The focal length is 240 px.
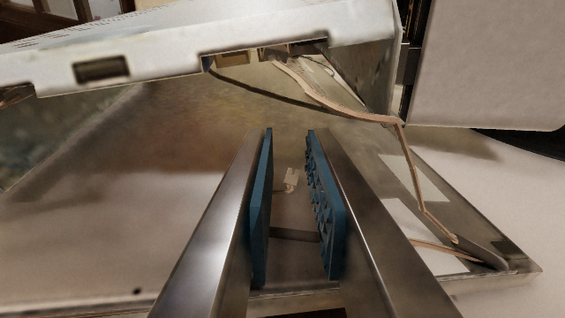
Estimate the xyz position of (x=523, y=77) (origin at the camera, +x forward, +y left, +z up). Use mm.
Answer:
(140, -138, 47)

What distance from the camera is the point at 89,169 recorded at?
0.358 feet

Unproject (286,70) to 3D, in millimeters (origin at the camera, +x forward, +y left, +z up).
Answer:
(59, -1, 22)

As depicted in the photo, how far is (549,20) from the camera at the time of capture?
12.3 centimetres

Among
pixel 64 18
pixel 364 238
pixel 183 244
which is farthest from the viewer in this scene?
pixel 64 18

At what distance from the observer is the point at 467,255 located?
98mm

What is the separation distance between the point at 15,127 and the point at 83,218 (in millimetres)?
40

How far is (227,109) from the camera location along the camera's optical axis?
0.595 ft

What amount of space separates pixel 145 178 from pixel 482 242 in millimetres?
151

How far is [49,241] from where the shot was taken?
0.260 feet

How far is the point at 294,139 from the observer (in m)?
0.159

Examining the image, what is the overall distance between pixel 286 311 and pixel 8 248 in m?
0.089

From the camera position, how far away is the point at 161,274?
2.98 inches

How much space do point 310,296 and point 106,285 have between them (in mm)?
61

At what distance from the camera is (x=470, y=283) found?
93mm

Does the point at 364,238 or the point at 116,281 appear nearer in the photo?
the point at 364,238

